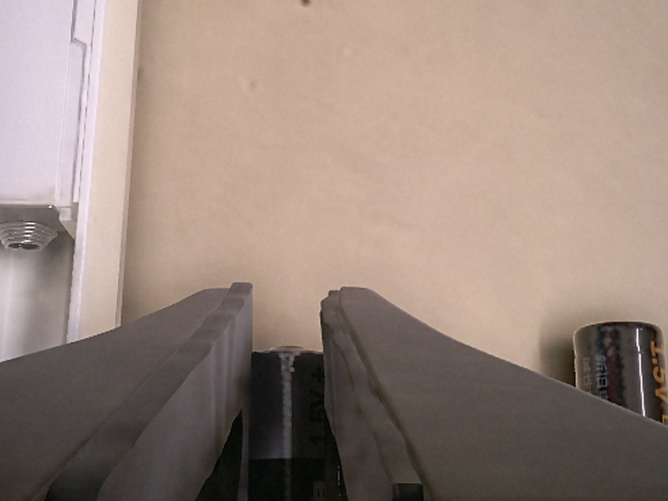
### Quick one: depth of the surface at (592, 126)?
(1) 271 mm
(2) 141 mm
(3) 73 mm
(2)

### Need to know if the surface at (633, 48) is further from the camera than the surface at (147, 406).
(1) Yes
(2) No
(1)

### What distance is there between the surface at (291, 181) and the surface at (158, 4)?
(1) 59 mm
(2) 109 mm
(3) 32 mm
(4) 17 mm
(3)

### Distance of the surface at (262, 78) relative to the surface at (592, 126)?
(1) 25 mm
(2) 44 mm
(2)

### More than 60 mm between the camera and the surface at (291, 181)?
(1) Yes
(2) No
(1)

